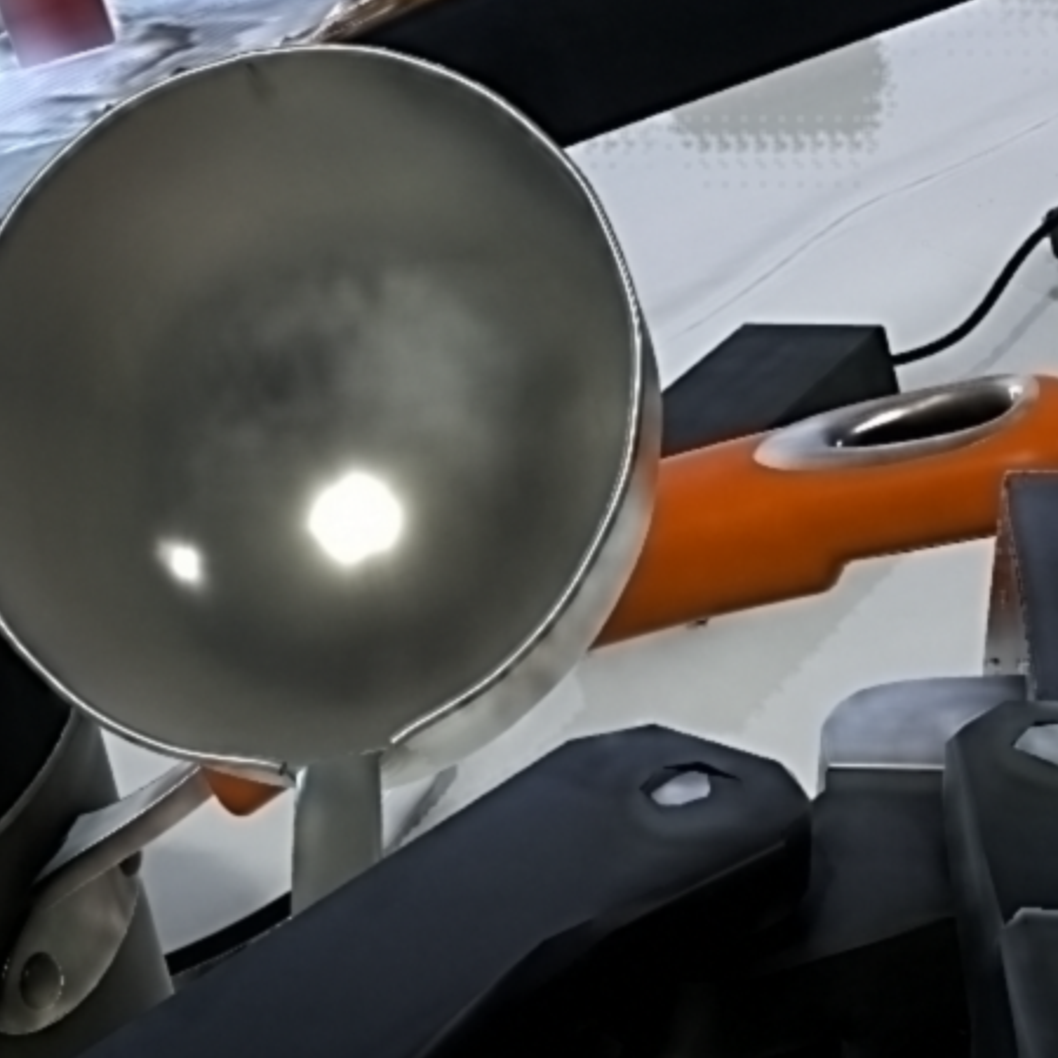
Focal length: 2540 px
What width must the gripper clear to close on the metal ladle (inches)? Roughly is fine. 3
